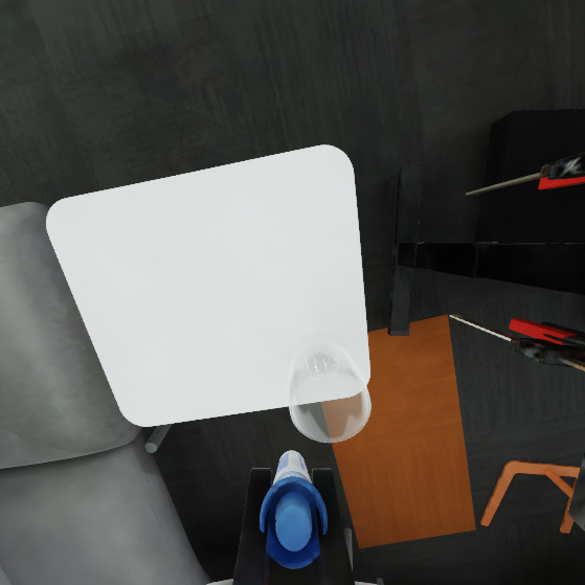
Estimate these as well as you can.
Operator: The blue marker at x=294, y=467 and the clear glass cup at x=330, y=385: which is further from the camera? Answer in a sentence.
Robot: Depth comparison of the blue marker at x=294, y=467 and the clear glass cup at x=330, y=385: the farther is the clear glass cup.
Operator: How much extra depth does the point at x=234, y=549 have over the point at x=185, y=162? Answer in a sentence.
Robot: The range offset of the point at x=234, y=549 beyond the point at x=185, y=162 is 38.2cm.
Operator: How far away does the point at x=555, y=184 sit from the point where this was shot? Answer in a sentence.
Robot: As far as I can tell, the point at x=555, y=184 is 33.1cm from the camera.
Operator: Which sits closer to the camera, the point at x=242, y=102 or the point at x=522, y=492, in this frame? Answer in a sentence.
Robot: For the point at x=242, y=102 versus the point at x=522, y=492, closer to the camera is the point at x=242, y=102.
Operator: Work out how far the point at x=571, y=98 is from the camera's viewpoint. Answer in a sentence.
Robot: As far as I can tell, the point at x=571, y=98 is 83.9cm from the camera.
